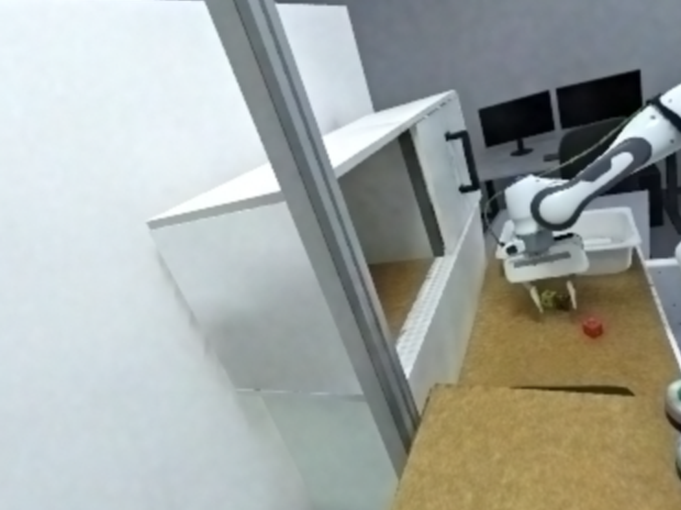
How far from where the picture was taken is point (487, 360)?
3.402ft

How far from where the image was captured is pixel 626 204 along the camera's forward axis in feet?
6.056

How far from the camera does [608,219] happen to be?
1.289 metres

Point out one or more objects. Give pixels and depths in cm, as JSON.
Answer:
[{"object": "white cabinet door", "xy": [446, 134], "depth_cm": 116.1}]

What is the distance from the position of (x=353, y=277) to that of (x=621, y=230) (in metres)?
1.165

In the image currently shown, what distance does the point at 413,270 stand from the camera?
109.2cm

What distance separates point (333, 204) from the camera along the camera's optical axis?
21.60 inches

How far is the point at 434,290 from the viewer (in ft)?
3.157

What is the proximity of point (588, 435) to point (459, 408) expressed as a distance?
18.6 cm

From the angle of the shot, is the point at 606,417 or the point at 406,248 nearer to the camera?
the point at 606,417

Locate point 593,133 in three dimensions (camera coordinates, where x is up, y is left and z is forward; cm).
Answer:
(73.4, -154.7, 221.7)

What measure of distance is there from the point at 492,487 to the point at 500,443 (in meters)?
0.066

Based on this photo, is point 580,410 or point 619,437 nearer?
point 619,437

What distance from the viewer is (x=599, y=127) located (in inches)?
86.34

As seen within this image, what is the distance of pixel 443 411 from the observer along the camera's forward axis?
2.159 ft

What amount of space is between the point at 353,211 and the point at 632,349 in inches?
30.66

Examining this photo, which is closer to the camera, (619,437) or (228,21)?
(228,21)

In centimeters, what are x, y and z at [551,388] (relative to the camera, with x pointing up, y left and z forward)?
(-23.2, -38.6, 69.5)
